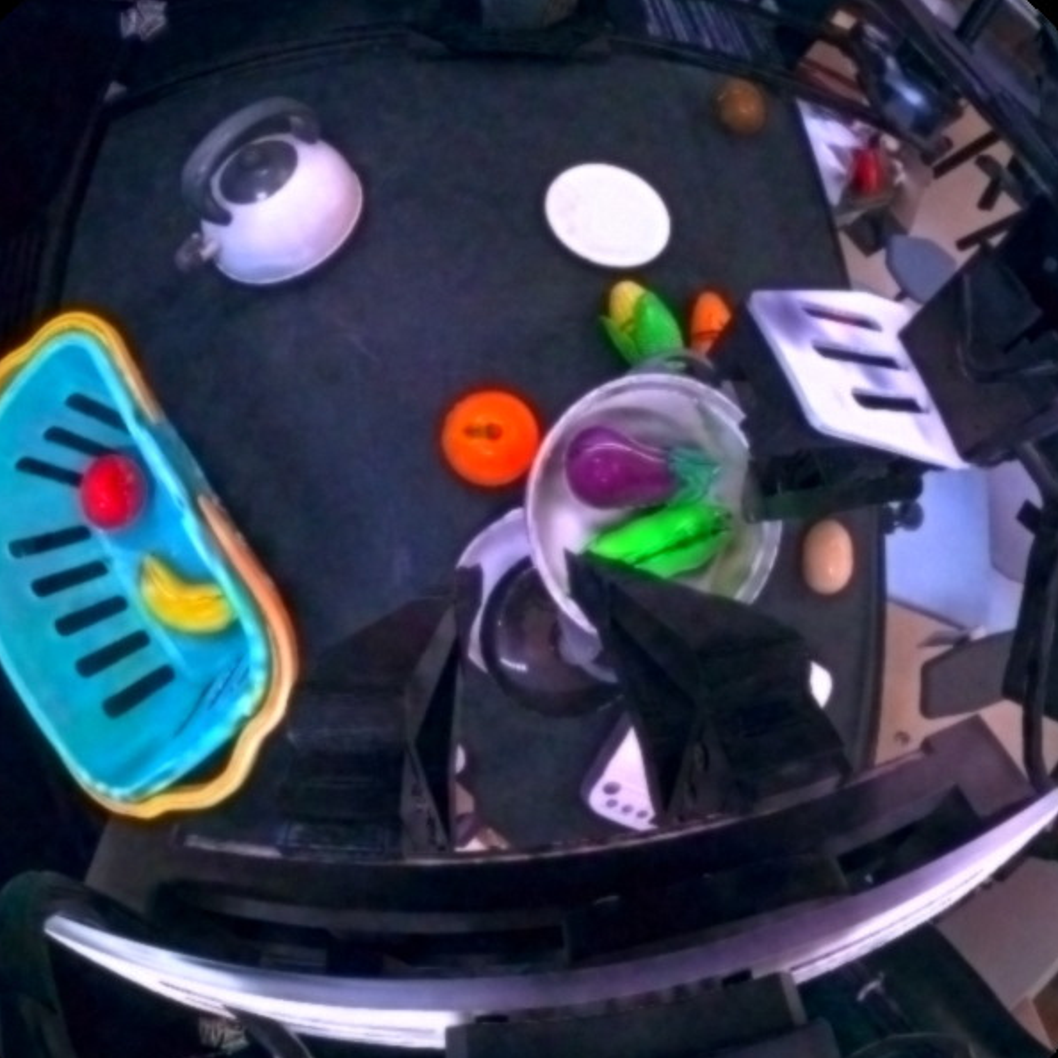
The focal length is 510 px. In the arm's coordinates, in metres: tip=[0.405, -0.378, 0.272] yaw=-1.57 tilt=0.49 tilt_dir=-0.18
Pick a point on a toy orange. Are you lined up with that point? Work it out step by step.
Toy orange: at (508, 433)
Going straight down, the gripper lands at: (489, 539)
Gap right in the picture ≈ 0.014 m
Gap up in the picture ≈ 0.063 m
Picture right, in the arm's axes = (cos(yaw), sin(yaw)) = (cos(-1.57), sin(-1.57)) = (0.001, -1.000)
Picture up, in the arm's axes = (-sin(yaw), cos(yaw)) = (1.000, 0.001)
Move = gap right × picture right + gap up × picture up = 0.014 × (0.001, -1.000) + 0.063 × (1.000, 0.001) = (0.063, -0.014) m
Target = tip + move = (0.405, -0.378) + (0.063, -0.014) = (0.468, -0.392) m
Distance to move = √(0.063² + (-0.014)²) = 0.065 m
Lined up (within 0.02 m)? 0.065 ≥ 0.02, so no
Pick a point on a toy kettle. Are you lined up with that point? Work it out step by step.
Toy kettle: at (316, 216)
Going straight down, the gripper lands at: (489, 539)
Gap right in the picture ≈ -0.102 m
Gap up in the picture ≈ 0.225 m
Picture right, in the arm's axes = (cos(yaw), sin(yaw)) = (cos(-1.57), sin(-1.57)) = (0.001, -1.000)
Picture up, in the arm's axes = (-sin(yaw), cos(yaw)) = (1.000, 0.001)
Move = gap right × picture right + gap up × picture up = -0.102 × (0.001, -1.000) + 0.225 × (1.000, 0.001) = (0.225, 0.102) m
Target = tip + move = (0.405, -0.378) + (0.225, 0.102) = (0.630, -0.276) m
Distance to move = √(0.225² + 0.102²) = 0.247 m
Lined up (within 0.02 m)? 0.247 ≥ 0.02, so no
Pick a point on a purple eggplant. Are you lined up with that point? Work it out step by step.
Purple eggplant: at (581, 444)
Going straight down, the gripper lands at: (489, 539)
Gap right in the picture ≈ 0.037 m
Gap up in the picture ≈ 0.045 m
Picture right, in the arm's axes = (cos(yaw), sin(yaw)) = (cos(-1.57), sin(-1.57)) = (0.001, -1.000)
Picture up, in the arm's axes = (-sin(yaw), cos(yaw)) = (1.000, 0.001)
Move = gap right × picture right + gap up × picture up = 0.037 × (0.001, -1.000) + 0.045 × (1.000, 0.001) = (0.045, -0.037) m
Target = tip + move = (0.405, -0.378) + (0.045, -0.037) = (0.450, -0.415) m
Distance to move = √(0.045² + (-0.037)²) = 0.058 m
Lined up (within 0.02 m)? 0.058 ≥ 0.02, so no
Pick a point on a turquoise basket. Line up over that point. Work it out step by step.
Turquoise basket: at (196, 529)
Going straight down, the gripper lands at: (489, 539)
Gap right in the picture ≈ -0.139 m
Gap up in the picture ≈ 0.023 m
Picture right, in the arm's axes = (cos(yaw), sin(yaw)) = (cos(-1.57), sin(-1.57)) = (0.001, -1.000)
Picture up, in the arm's axes = (-sin(yaw), cos(yaw)) = (1.000, 0.001)
Move = gap right × picture right + gap up × picture up = -0.139 × (0.001, -1.000) + 0.023 × (1.000, 0.001) = (0.023, 0.139) m
Target = tip + move = (0.405, -0.378) + (0.023, 0.139) = (0.428, -0.239) m
Distance to move = √(0.023² + 0.139²) = 0.141 m
Lined up before moving (within 0.02 m)? 0.141 ≥ 0.02, so no
